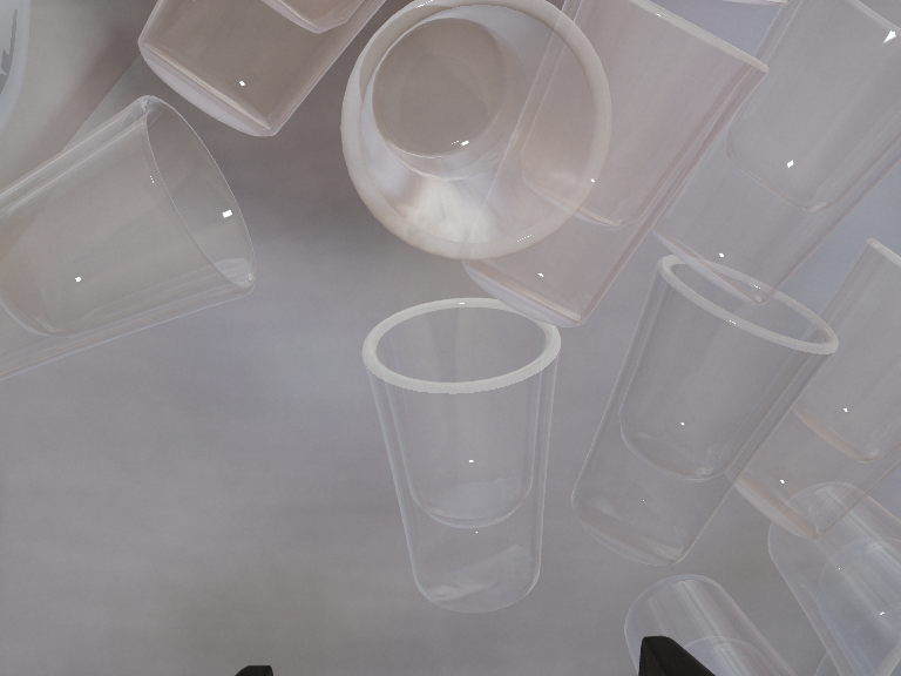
Input: lateral delta fingertips to the point at x=85, y=543
(in inches)
Output: Best guess: 2.8 inches left.
Input: How far should I advance the hand so its fingertips are level with the small clear glass at pixel x=432, y=379 in inches?
Output: 3.3 inches along the approach axis.
Input: i need the depth for the point at x=303, y=119
(in inches)
Output: The depth is 6.7 inches.
Input: Distance of the point at x=555, y=426 from the gripper fingertips in inches?
Output: It's 3.6 inches.
Input: Would you say the point at x=303, y=119 is left or right of the gripper?
Output: Left, no doubt.
